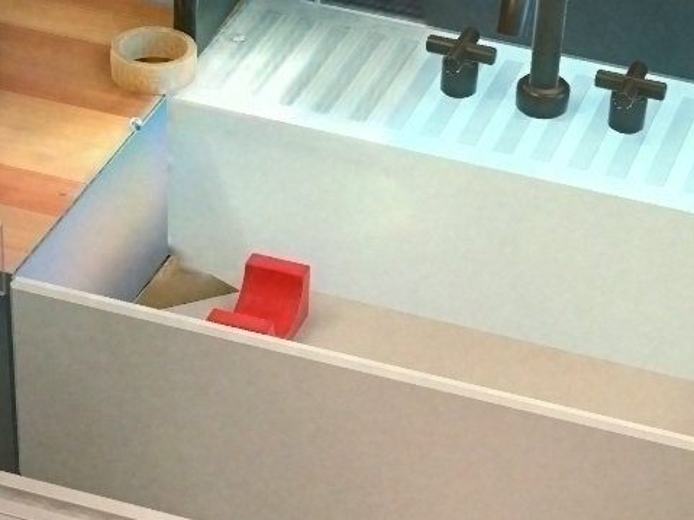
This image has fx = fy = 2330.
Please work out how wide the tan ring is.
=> Around 4.1 cm
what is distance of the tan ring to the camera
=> Around 112.7 cm
